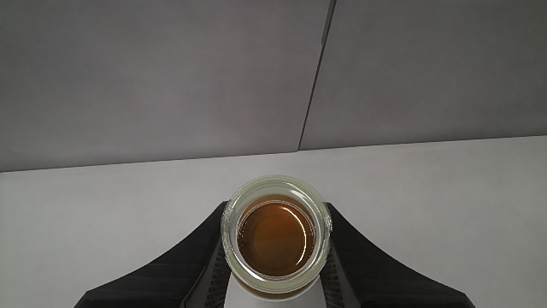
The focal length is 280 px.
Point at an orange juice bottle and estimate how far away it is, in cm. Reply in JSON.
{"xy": [279, 223], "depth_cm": 12.9}
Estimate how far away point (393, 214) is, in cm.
31.5
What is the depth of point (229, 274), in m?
0.11
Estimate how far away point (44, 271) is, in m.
0.29
